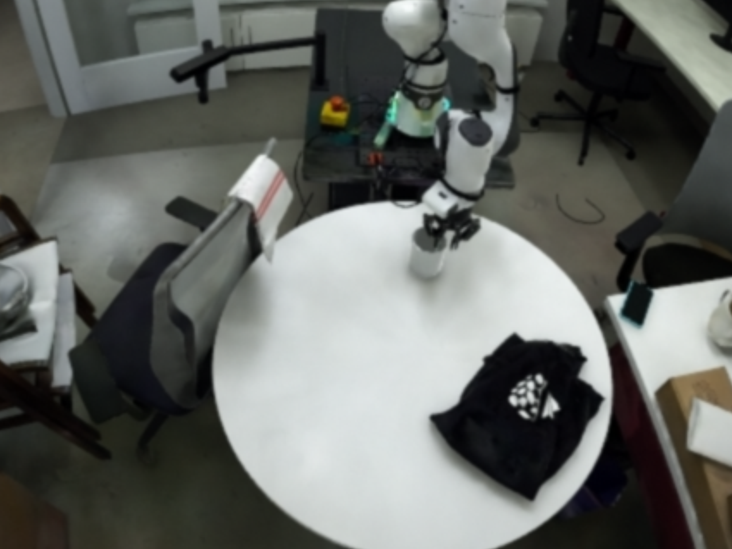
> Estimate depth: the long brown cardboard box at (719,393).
3.6 ft
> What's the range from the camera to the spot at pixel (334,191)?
7.4 ft
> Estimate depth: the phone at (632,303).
4.3 ft
